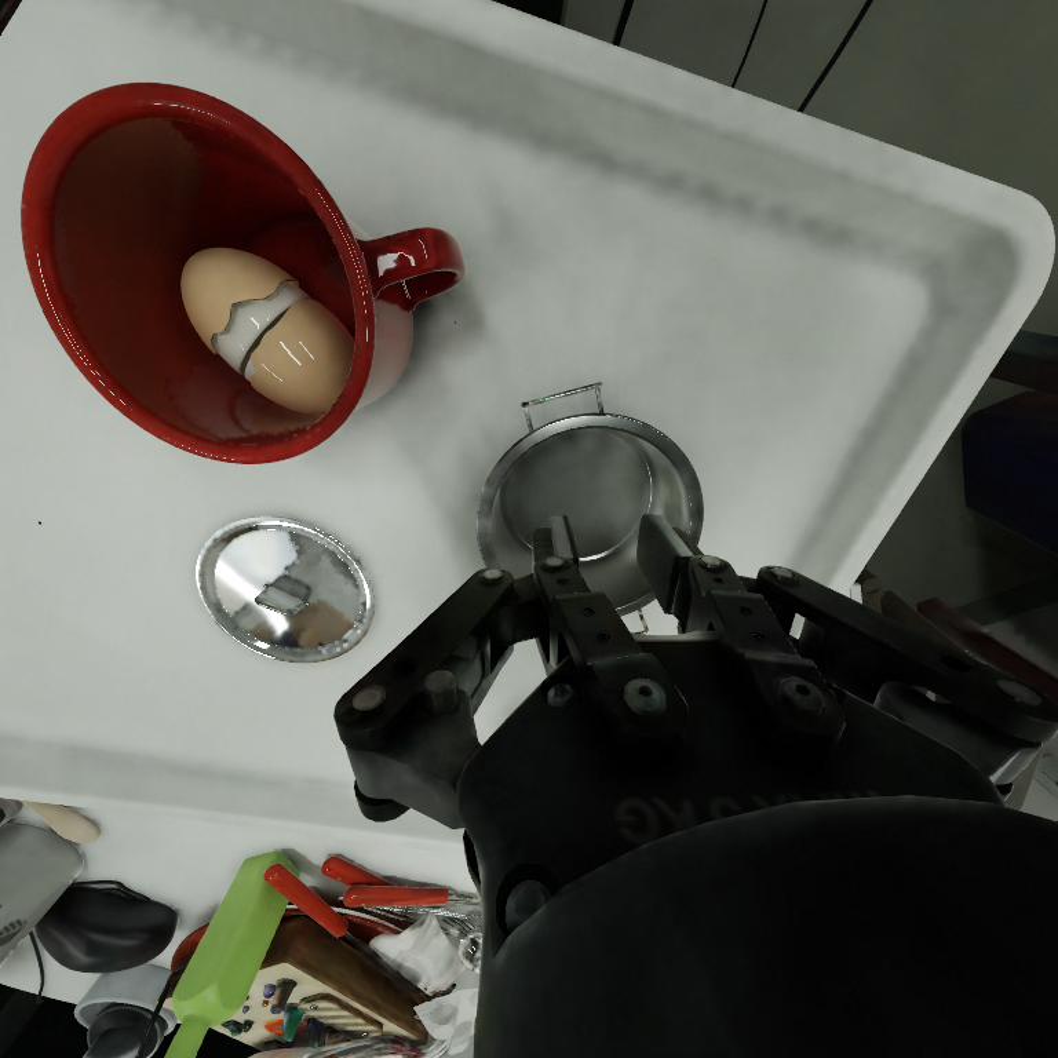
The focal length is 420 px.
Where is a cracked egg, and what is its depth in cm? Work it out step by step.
Location: (295, 329)
Edge pixels: (231, 366), (299, 288)
Apparent size = sqrt((299 - 231)^2 + (366 - 288)^2) = 103 px
Actual size: about 4.0 cm
Depth = focal length * actual size / apparent size = 420 * 4.0 / 103 = 16.3 cm
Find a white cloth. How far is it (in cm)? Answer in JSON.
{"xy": [409, 956], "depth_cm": 38.8}
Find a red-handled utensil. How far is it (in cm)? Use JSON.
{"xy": [334, 868], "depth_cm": 35.3}
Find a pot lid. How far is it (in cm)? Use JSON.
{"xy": [329, 609], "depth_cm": 25.4}
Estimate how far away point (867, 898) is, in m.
0.029
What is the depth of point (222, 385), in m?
0.166
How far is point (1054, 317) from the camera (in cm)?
87.1
